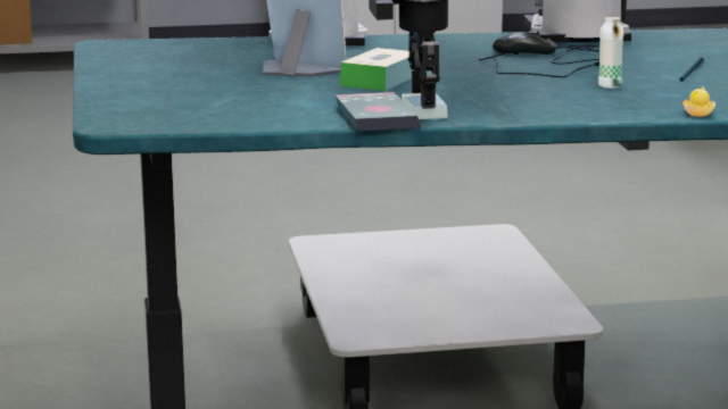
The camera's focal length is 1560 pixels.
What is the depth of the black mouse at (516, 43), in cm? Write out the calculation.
Real size ~ 11.4 cm
Endpoints: (492, 43), (556, 43)
Size in pixels = 556 - 492 = 64 px
Depth = focal length * real size / size in pixels = 1560 * 11.4 / 64 = 277.9 cm
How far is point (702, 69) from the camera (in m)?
2.700
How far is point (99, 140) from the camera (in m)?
2.291
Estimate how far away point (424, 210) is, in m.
4.400
